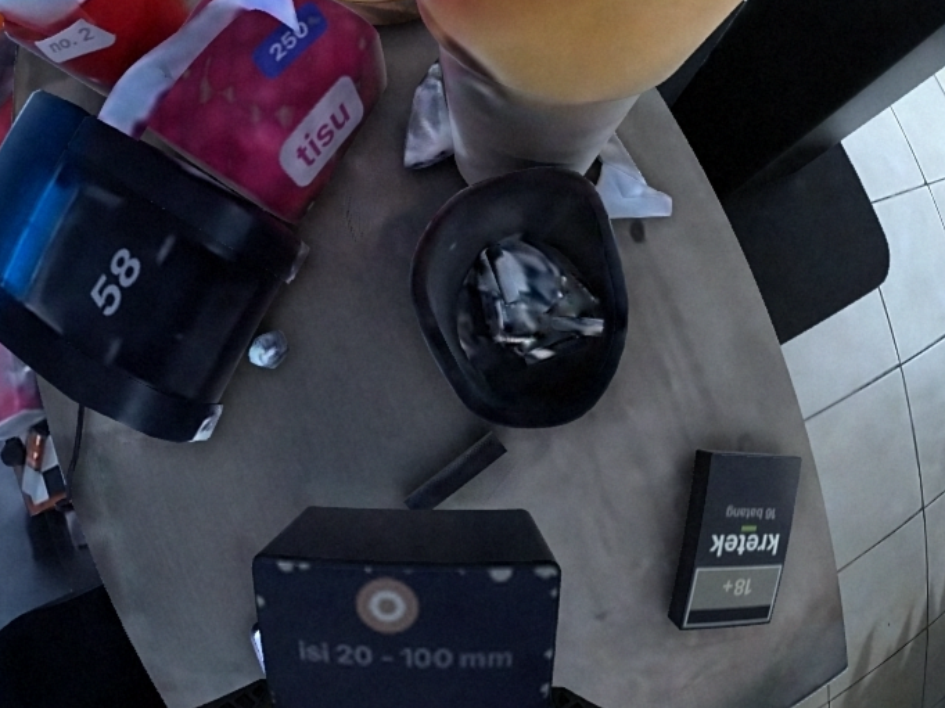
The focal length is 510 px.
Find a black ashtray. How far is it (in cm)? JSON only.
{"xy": [554, 212], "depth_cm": 19.5}
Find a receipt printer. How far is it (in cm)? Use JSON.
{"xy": [136, 322], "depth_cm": 18.0}
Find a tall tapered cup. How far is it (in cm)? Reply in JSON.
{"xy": [563, 18], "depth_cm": 8.1}
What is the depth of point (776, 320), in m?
0.584
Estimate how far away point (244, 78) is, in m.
0.179
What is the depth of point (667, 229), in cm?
23.0
